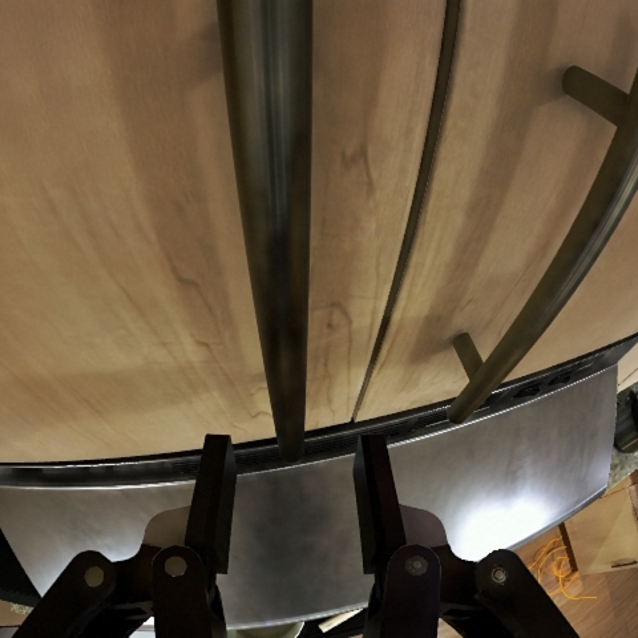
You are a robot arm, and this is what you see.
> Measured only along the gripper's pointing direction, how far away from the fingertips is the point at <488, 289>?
54 millimetres
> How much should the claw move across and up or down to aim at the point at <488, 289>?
83 millimetres right and 31 millimetres up
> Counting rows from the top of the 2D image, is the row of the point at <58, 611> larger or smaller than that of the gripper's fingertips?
larger
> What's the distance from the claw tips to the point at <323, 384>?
72 millimetres
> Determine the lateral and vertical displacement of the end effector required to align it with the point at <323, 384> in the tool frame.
15 millimetres right and 29 millimetres down
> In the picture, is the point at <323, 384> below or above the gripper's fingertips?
above
